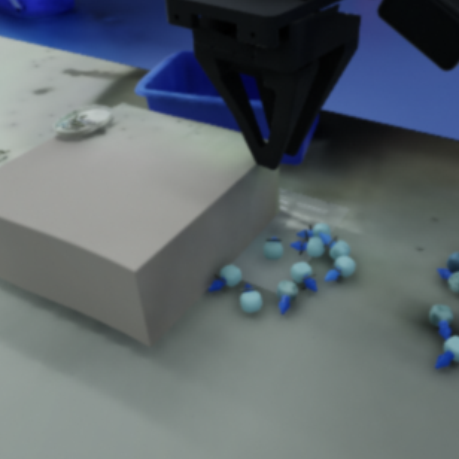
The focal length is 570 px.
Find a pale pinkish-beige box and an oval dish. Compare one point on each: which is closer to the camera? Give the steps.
Pale pinkish-beige box: pixel (93, 236), depth ≈ 30.3 cm
Oval dish: pixel (93, 114), depth ≈ 41.3 cm
Comparison: 30.3 < 41.3
Closer to the camera: pale pinkish-beige box
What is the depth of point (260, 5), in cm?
25.1
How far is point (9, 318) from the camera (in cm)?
33.7
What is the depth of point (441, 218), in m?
0.41
